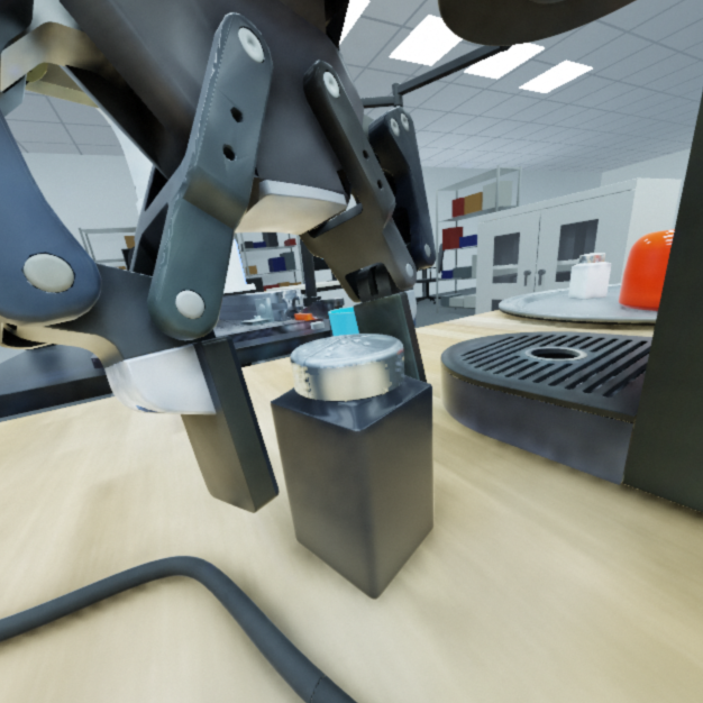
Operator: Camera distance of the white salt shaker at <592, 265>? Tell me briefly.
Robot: 20.2 in or so.
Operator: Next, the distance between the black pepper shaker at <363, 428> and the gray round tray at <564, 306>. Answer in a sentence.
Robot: The distance is about 20.5 in.
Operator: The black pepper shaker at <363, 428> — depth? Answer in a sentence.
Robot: It's about 2.8 in away.
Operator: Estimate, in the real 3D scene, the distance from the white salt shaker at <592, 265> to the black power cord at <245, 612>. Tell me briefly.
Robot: About 24.0 in, straight-line.
